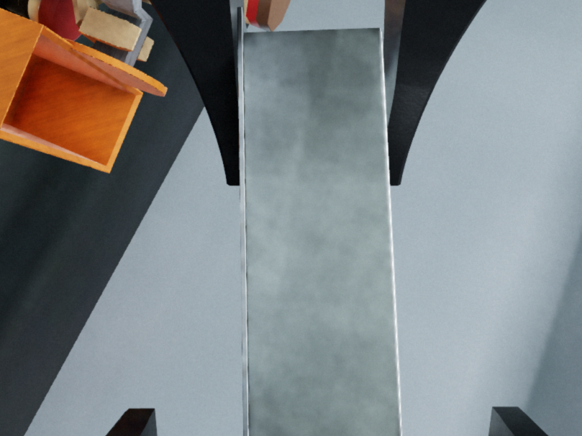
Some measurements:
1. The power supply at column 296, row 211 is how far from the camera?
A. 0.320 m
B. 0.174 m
B.
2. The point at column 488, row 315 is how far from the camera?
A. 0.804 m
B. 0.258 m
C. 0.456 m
A.
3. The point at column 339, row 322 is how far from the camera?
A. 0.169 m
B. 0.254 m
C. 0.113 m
A.
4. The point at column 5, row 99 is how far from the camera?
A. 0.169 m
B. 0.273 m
B.
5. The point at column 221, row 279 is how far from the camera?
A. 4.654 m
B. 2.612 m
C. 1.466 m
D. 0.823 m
D.
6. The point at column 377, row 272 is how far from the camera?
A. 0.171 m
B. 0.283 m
A.
